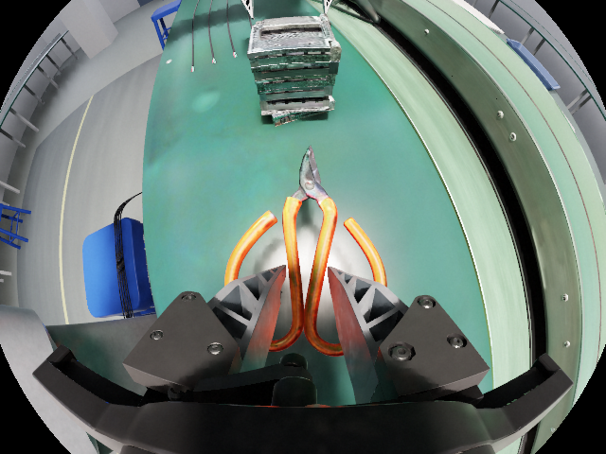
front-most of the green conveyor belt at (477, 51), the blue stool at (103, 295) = the green conveyor belt
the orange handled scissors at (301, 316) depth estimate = 108mm
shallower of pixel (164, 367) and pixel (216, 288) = pixel (164, 367)
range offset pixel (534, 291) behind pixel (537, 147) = 47mm
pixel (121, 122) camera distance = 1213mm
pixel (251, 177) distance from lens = 223mm
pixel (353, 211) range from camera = 213mm
